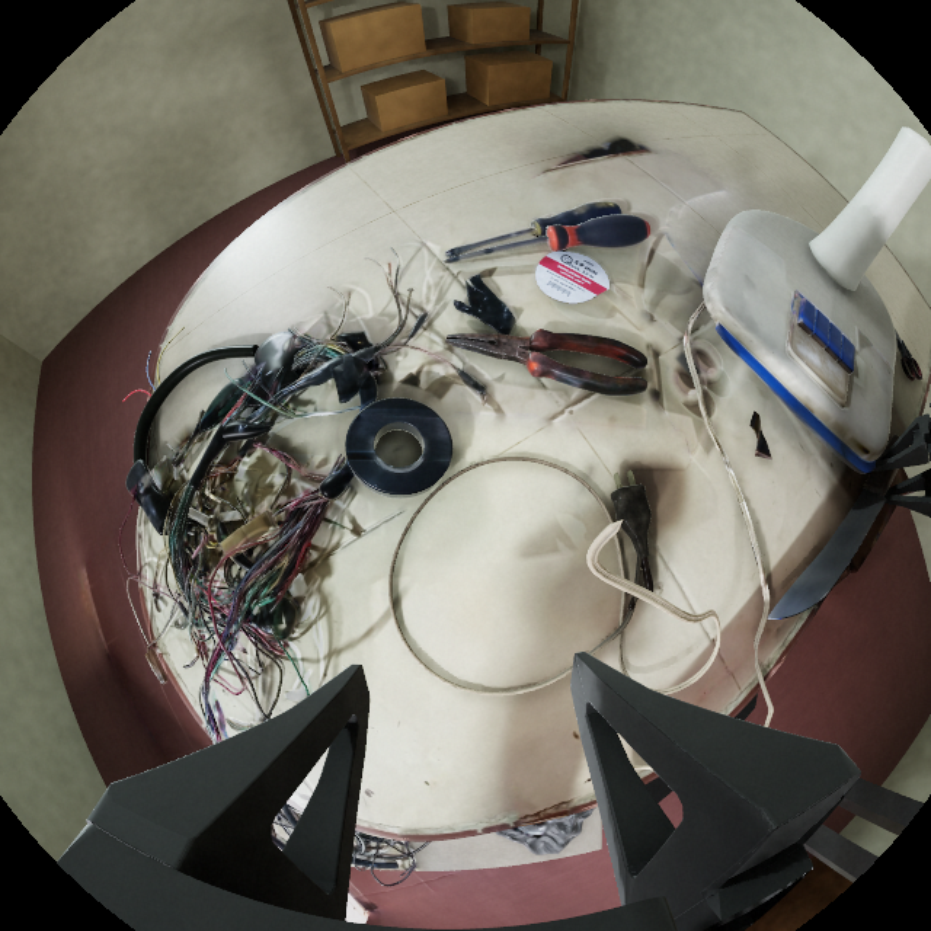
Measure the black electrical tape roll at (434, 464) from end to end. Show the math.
True size ≈ 7.5 cm
Edges: (345, 448), (452, 448)
Size in the image = 452 - 345 = 107 px
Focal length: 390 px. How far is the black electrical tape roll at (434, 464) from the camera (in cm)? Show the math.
Distance from the camera = focal length × true size / size in the image = 390 × 7.5 / 107 = 27.3 cm
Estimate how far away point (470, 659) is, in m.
0.250
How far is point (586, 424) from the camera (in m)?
0.292
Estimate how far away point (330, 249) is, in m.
0.357
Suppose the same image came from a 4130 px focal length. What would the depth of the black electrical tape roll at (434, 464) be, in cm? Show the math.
Distance from the camera = focal length × true size / size in the image = 4130 × 7.5 / 107 = 289.5 cm
